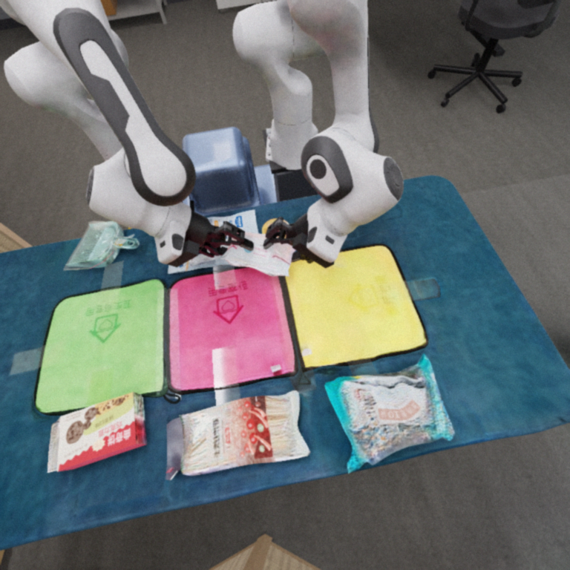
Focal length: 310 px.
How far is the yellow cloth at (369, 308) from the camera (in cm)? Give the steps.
Real size ≈ 40.2 cm
Opposite edges: (278, 331), (439, 292)
Size in the image = √((439 − 278)² + (331 − 292)²) = 166 px
Distance = focal length × real size / size in the image = 310 × 40.2 / 166 = 75.1 cm
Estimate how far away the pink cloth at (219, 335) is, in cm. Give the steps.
Real size ≈ 28.9 cm
Opposite edges: (155, 356), (276, 317)
Size in the image = √((276 − 155)² + (356 − 317)²) = 127 px
Distance = focal length × real size / size in the image = 310 × 28.9 / 127 = 70.5 cm
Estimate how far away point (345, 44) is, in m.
0.46
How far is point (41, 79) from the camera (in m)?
0.63
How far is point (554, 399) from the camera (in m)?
0.61
